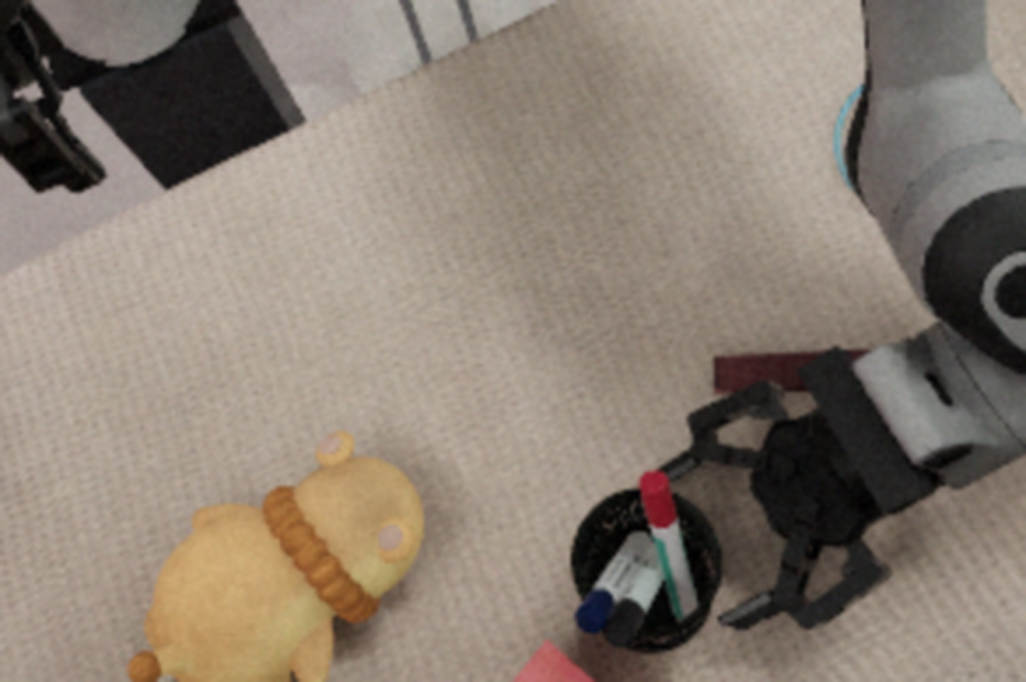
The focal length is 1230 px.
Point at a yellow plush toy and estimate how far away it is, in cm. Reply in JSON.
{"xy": [229, 648], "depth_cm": 77.1}
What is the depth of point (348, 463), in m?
0.824
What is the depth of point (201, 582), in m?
0.778
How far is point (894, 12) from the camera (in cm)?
65.2
